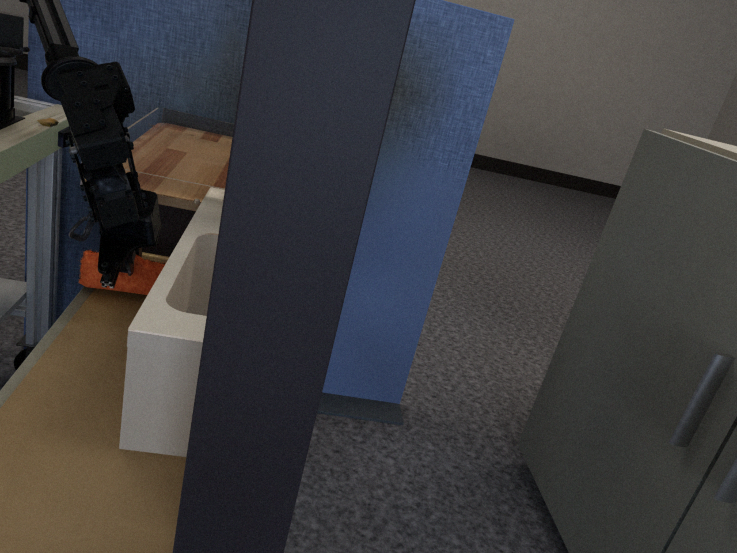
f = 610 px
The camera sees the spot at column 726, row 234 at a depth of 79 cm.
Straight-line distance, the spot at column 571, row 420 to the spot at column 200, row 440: 91 cm.
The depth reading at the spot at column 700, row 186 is 86 cm.
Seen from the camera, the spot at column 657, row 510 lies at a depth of 83 cm.
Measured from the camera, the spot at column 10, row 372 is 118 cm away.
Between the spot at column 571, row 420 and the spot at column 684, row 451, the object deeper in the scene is the spot at column 571, row 420.
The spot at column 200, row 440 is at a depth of 30 cm.
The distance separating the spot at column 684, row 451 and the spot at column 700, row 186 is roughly 37 cm.
